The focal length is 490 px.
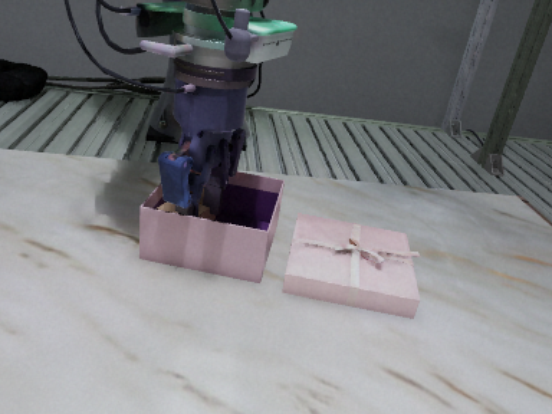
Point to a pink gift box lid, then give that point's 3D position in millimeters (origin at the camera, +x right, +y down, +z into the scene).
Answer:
(327,265), at (59, 67, 568)

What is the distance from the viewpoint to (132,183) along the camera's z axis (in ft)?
2.418

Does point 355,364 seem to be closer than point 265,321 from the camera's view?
Yes

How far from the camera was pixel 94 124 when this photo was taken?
3.080 ft

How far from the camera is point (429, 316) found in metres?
0.554

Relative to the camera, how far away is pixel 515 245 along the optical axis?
0.739 m

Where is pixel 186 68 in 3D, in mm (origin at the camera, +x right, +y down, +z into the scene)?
(-86, -132, 468)

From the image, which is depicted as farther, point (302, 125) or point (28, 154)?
point (302, 125)

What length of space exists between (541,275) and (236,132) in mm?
456

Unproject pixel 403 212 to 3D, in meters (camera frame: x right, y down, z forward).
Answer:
(0.203, 0.008, 0.784)

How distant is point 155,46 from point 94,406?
307mm

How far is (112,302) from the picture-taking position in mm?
500

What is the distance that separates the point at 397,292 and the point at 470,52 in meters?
0.822

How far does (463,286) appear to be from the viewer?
618 mm

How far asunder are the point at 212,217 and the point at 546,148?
975mm

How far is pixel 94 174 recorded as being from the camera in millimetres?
744

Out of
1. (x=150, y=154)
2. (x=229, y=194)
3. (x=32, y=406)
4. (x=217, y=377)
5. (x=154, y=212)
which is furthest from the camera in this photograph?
(x=150, y=154)

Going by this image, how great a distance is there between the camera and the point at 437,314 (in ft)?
1.840
